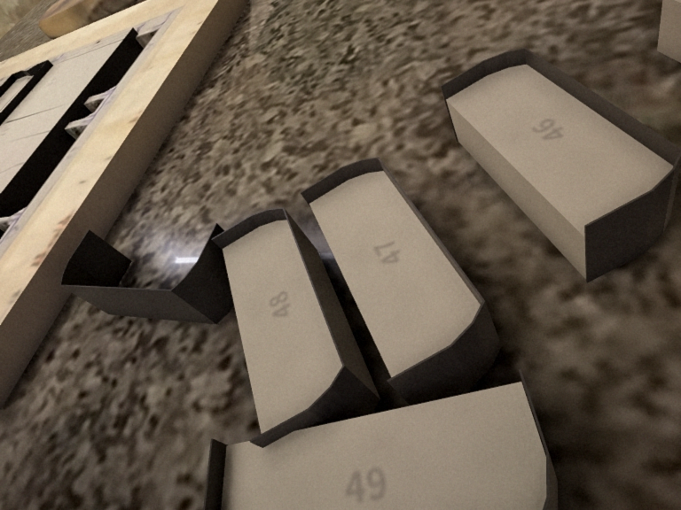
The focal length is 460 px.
A straight line from the pale grey block located at x=432, y=349 to the spot at pixel x=113, y=120 would be 9.0 inches long.
The actual distance between the spot at pixel x=492, y=312 and the spot at pixel x=621, y=352 is close to 1.1 inches.
The range from the camera to the thin dark bent strip located at x=199, y=289 is 5.7 inches.
Between the spot at pixel x=559, y=419 and the thin dark bent strip located at x=199, y=289, the distance is 4.2 inches.
Measured from the camera, the pale grey block located at x=432, y=349 is 3.9 inches away.
The distance separating the spot at pixel x=303, y=303 and the spot at pixel x=173, y=257 is roughly 3.6 inches.
